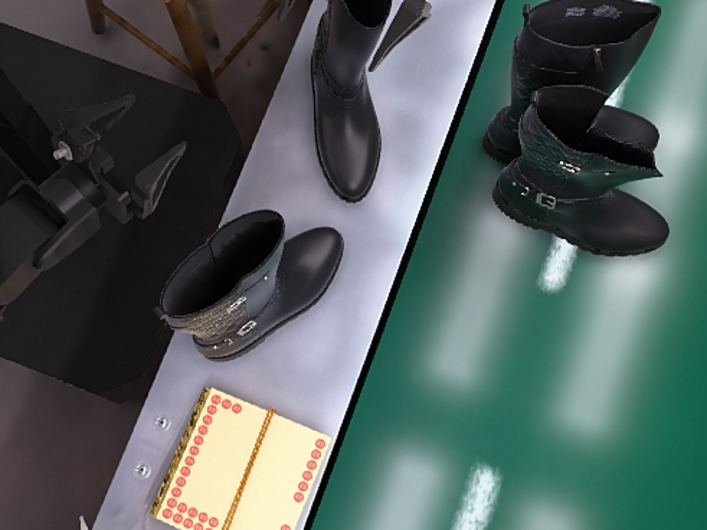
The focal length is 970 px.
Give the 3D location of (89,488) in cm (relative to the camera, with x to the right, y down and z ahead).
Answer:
(-52.9, 44.9, 193.9)

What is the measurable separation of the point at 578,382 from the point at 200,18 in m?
1.310

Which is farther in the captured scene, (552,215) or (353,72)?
(552,215)

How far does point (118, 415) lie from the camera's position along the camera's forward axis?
77.68 inches

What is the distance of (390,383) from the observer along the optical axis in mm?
1271

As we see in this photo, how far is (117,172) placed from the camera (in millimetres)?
1837

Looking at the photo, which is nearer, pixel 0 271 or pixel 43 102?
pixel 0 271

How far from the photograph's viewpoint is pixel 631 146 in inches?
41.26

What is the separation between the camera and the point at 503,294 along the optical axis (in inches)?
51.30

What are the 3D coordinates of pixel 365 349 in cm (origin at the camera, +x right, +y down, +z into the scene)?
(1.5, 10.8, 125.7)

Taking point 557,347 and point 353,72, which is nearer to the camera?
point 353,72

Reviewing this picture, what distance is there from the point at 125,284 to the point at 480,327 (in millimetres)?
772

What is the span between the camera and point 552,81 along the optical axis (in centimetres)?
109.9

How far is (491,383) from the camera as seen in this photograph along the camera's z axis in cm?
127.6

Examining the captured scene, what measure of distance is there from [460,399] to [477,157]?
332 millimetres

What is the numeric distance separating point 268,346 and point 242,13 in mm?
1158

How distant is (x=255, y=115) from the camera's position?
2129 mm
